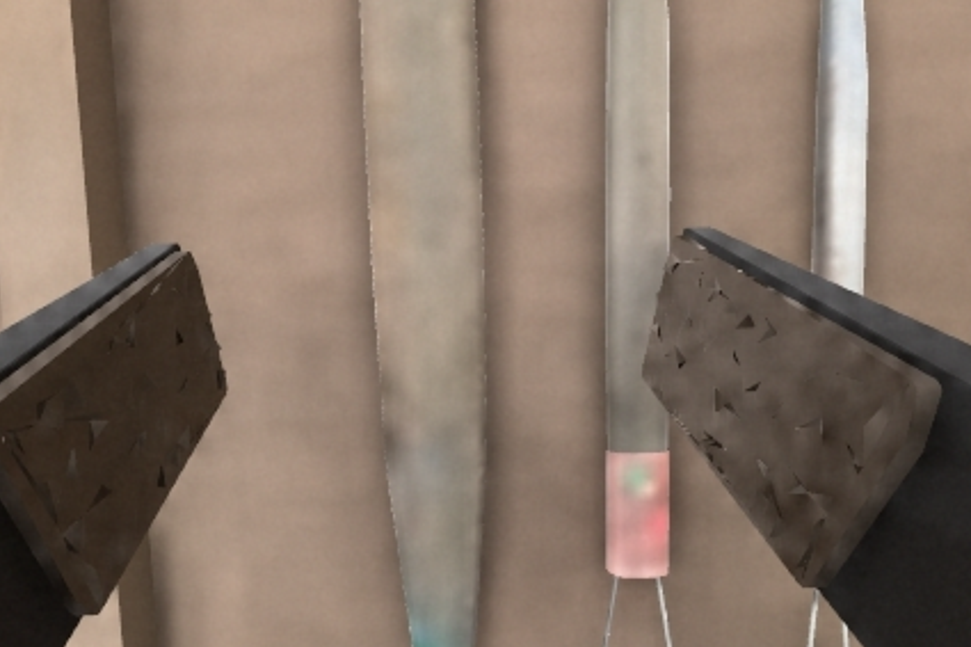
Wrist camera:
Question: how far left-right is the spot at pixel x=284, y=312 relative to the hand
Answer: 3.7 centimeters left

Question: Along the line the hand is pointing, how far ahead of the fingertips does the spot at pixel x=284, y=312 lie?
Answer: 4.8 centimeters

